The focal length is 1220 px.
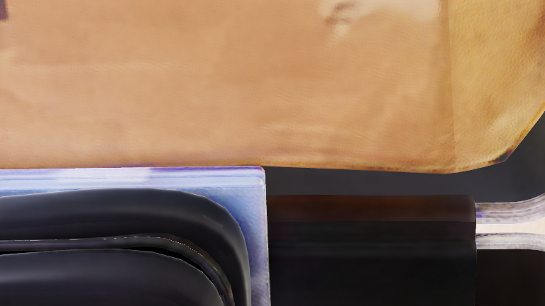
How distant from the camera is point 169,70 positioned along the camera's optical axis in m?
0.461

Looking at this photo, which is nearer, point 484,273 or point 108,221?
point 108,221

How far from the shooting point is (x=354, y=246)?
0.491 m

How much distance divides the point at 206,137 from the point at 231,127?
0.012m

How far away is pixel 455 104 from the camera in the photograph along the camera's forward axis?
44.5 cm

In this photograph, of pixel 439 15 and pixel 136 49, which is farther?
pixel 136 49

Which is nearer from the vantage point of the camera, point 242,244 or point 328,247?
point 242,244

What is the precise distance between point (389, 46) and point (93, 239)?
4.93 inches

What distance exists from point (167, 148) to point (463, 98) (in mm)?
116

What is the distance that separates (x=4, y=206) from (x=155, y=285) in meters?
0.071

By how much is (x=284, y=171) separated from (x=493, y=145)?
107 millimetres

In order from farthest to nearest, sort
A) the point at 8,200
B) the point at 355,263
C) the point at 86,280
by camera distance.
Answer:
the point at 355,263
the point at 8,200
the point at 86,280

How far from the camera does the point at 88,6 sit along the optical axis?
457 millimetres

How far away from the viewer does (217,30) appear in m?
0.449

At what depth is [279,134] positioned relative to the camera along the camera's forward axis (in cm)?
46.4

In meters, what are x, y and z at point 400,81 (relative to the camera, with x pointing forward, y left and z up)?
(0.441, -0.046, 0.026)

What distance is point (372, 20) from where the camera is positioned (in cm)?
43.1

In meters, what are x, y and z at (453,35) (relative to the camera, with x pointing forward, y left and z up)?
(0.428, -0.064, 0.041)

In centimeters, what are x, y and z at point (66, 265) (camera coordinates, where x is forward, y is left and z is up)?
(41.3, 7.0, -3.8)

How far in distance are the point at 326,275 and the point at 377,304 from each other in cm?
2.5

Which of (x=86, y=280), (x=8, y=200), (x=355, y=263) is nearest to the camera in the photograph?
(x=86, y=280)

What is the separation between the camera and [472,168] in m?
0.463

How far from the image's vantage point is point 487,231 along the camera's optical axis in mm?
1466
